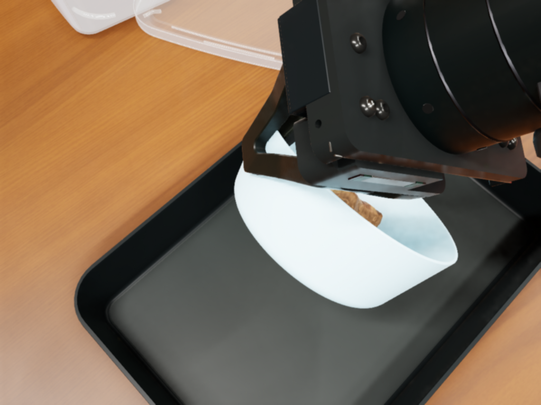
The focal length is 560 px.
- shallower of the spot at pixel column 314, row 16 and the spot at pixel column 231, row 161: The spot at pixel column 314, row 16.
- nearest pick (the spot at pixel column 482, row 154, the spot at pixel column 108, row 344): The spot at pixel column 482, row 154.
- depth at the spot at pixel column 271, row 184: 243 millimeters.
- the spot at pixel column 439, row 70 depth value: 155 millimeters.
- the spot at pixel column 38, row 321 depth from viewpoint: 357 millimeters.
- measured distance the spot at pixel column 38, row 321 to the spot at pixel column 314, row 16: 286 millimeters.
